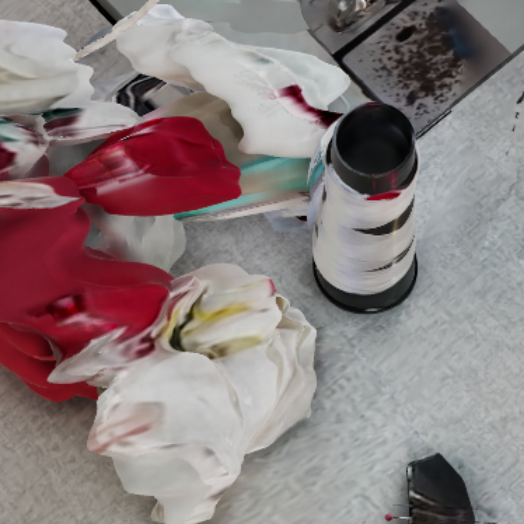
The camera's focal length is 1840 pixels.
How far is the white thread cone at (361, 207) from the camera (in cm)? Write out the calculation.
Real span ≈ 4.0 cm
Edges: (319, 207), (414, 209)
Apparent span = √((414 - 319)² + (209 - 207)²) = 95 px
Depth = focal length · real span / apparent span = 1840 · 4.0 / 95 = 77.5 cm
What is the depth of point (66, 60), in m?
0.804
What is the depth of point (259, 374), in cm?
77.5
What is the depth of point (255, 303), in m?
0.780
